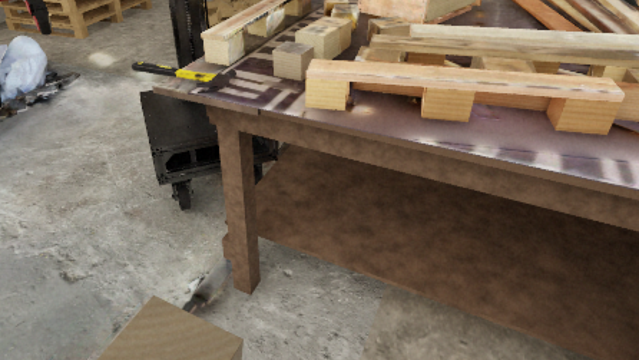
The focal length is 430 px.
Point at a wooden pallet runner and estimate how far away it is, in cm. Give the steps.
Pixel: (452, 102)
Edges: (463, 121), (466, 69)
Size in the image = √((466 − 463)² + (121 − 69)²) = 52 px
Actual size ≈ 11.0 cm
Distance = focal length × actual size ÷ size in the image = 430 × 11.0 ÷ 52 = 91.0 cm
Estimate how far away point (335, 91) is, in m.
0.954
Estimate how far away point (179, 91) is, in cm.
110.2
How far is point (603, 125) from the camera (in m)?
0.836
